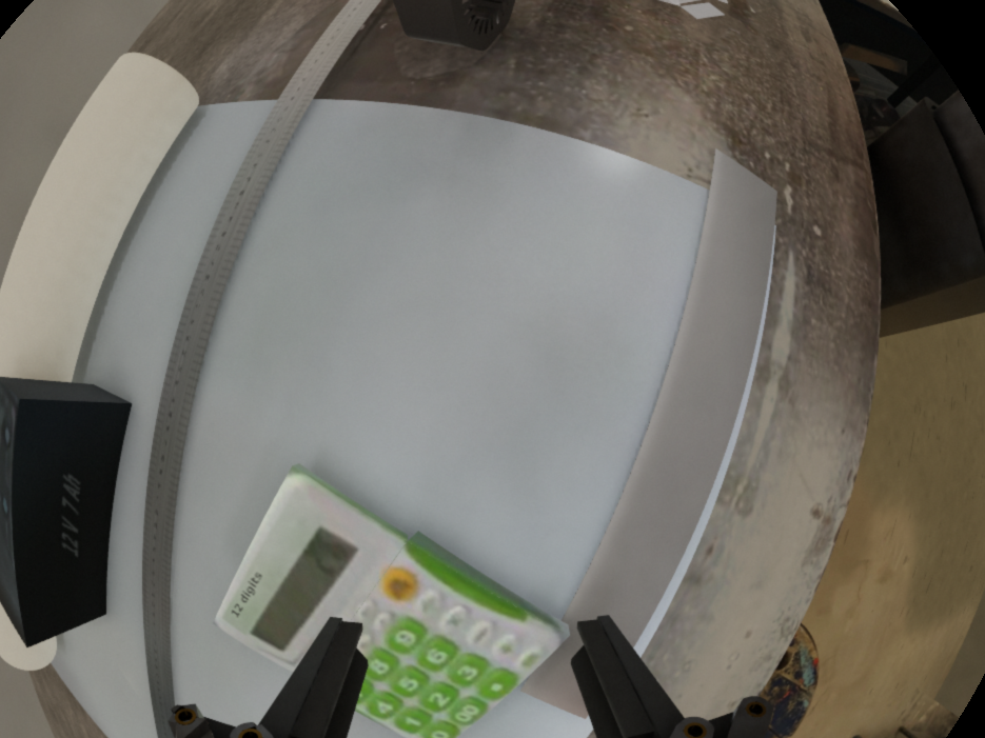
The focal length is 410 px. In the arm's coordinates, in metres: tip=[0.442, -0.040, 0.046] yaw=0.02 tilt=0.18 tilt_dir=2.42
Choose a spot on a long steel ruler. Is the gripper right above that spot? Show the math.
Long steel ruler: at (160, 687)
Spot straight below the gripper: (477, 595)
Offset right in the image ≈ -0.267 m
Offset up in the image ≈ -0.154 m
Image right, in the arm's axes = (cos(yaw), sin(yaw)) = (cos(0.02), sin(0.02)) = (1.000, 0.020)
Image up, in the arm's axes = (-sin(yaw), cos(yaw)) = (-0.020, 1.000)
Move = offset right * image right + offset up * image up = -0.267 * (1.000, 0.020) + (-0.154) * (-0.020, 1.000) = (-0.264, -0.159) m
New position = tip + move = (0.442, -0.040) + (-0.264, -0.159) = (0.178, -0.199) m
Length of the move = sqrt((-0.264)^2 + (-0.159)^2) = 0.308 m
Lined up (within 0.02 m)? 0.308 >= 0.02, so no
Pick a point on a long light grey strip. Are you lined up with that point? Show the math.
Long light grey strip: at (657, 532)
Spot straight below the gripper: (477, 595)
Offset right in the image ≈ 0.087 m
Offset up in the image ≈ 0.025 m
Image right, in the arm's axes = (cos(yaw), sin(yaw)) = (cos(0.02), sin(0.02)) = (1.000, 0.020)
Image up, in the arm's axes = (-sin(yaw), cos(yaw)) = (-0.020, 1.000)
Move = offset right * image right + offset up * image up = 0.087 * (1.000, 0.020) + 0.025 * (-0.020, 1.000) = (0.086, 0.027) m
New position = tip + move = (0.442, -0.040) + (0.086, 0.027) = (0.528, -0.013) m
Length of the move = sqrt(0.086^2 + 0.027^2) = 0.090 m
Lined up (within 0.02 m)? 0.090 >= 0.02, so no
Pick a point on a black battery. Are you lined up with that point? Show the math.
Black battery: at (64, 453)
Spot straight below the gripper: (477, 595)
Offset right in the image ≈ -0.262 m
Offset up in the image ≈ 0.054 m
Image right, in the arm's axes = (cos(yaw), sin(yaw)) = (cos(0.02), sin(0.02)) = (1.000, 0.020)
Image up, in the arm's axes = (-sin(yaw), cos(yaw)) = (-0.020, 1.000)
Move = offset right * image right + offset up * image up = -0.262 * (1.000, 0.020) + 0.054 * (-0.020, 1.000) = (-0.263, 0.049) m
New position = tip + move = (0.442, -0.040) + (-0.263, 0.049) = (0.179, 0.009) m
Length of the move = sqrt((-0.263)^2 + 0.049^2) = 0.268 m
Lined up (within 0.02 m)? 0.268 >= 0.02, so no
